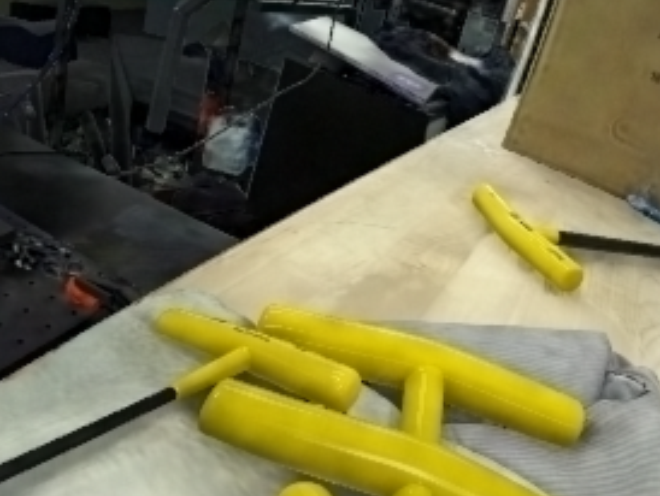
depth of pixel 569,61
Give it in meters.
Roughly 0.602 meters.
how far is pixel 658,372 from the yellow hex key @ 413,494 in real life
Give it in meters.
Roughly 0.242 meters.
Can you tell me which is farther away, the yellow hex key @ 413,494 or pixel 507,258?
Pixel 507,258.
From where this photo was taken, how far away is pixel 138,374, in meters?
Roughly 0.176 meters.
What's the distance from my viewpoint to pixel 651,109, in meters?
Roughly 0.576 meters.
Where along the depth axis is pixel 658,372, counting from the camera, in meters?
Roughly 0.313 meters.
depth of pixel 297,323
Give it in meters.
Roughly 0.207 meters.
